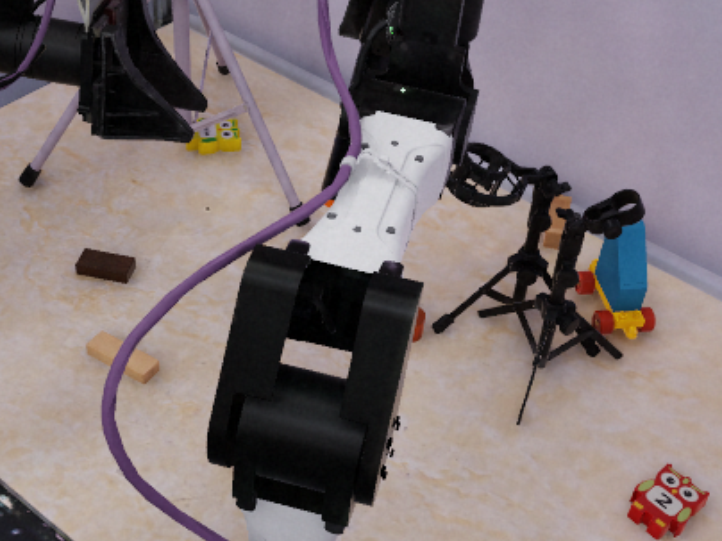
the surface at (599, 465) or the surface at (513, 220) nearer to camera The nearer to the camera, of the surface at (599, 465) and the surface at (513, 220), is the surface at (599, 465).
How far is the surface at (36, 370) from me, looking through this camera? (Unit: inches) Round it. The surface at (36, 370) has a depth from the camera of 45 in.
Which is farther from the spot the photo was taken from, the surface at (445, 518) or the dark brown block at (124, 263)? Of the surface at (445, 518) and the dark brown block at (124, 263), the camera is farther from the dark brown block at (124, 263).
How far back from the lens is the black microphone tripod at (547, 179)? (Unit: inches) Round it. Seen from the camera, the black microphone tripod at (547, 179) lies at a depth of 44 in.
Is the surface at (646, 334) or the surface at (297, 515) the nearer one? Of the surface at (646, 334) and the surface at (297, 515), the one in front from the camera's view is the surface at (297, 515).
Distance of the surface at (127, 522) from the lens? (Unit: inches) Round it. Along the camera's viewing axis, the surface at (127, 522) is 40 in out.
